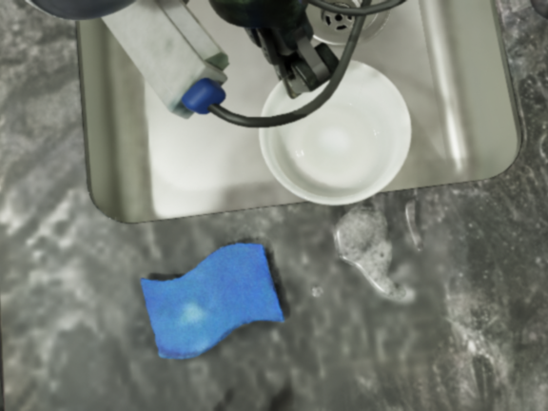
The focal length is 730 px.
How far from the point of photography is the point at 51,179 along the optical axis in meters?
0.662

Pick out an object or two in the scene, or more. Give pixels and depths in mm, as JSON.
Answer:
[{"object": "blue sponge", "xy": [252, 296], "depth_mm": 616}]

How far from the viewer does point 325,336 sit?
628mm

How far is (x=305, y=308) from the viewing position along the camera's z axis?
0.633 metres

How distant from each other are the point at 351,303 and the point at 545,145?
0.736ft

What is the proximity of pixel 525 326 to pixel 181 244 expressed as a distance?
304mm

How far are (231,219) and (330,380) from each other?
163mm

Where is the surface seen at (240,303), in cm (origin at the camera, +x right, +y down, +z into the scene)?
(-2.8, 8.2, 61.5)

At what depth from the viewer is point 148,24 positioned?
16.42 inches

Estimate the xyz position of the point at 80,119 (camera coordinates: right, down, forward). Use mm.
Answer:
(-180, -80, 673)

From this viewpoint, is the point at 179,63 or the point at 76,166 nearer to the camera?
the point at 179,63

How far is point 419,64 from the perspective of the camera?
2.726 ft

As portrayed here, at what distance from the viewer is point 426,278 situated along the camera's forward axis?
2.089 feet

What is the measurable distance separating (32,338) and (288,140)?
0.924 ft

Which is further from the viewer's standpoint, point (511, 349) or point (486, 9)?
point (486, 9)

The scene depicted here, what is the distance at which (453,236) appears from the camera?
0.644 meters

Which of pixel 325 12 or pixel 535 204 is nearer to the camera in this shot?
pixel 535 204

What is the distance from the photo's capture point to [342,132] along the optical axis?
61.4cm
